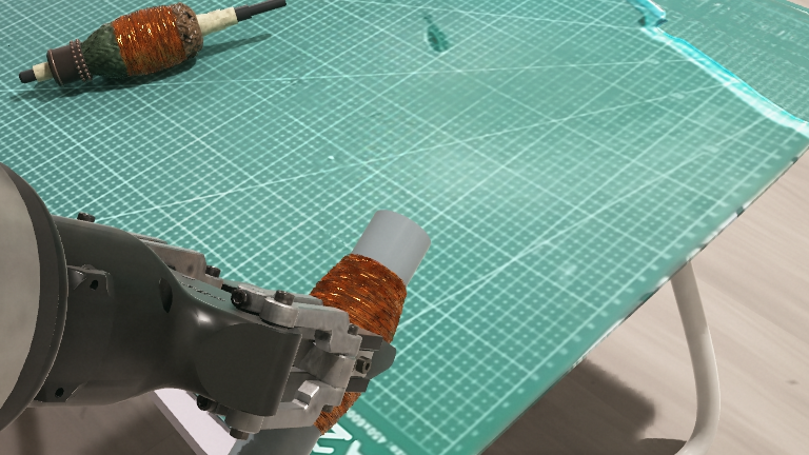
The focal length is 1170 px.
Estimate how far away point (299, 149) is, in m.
0.65
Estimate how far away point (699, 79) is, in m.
0.67
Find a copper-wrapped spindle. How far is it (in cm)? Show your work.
Location: (122, 38)
Edges: (142, 9), (162, 70)
Apparent span = √((162 − 142)² + (70 − 9)²) = 64 px
Real span ≈ 3.8 cm
Distance from the camera = focal length × real span ÷ apparent span = 1170 × 3.8 ÷ 64 = 69.5 cm
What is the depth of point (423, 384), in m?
0.52
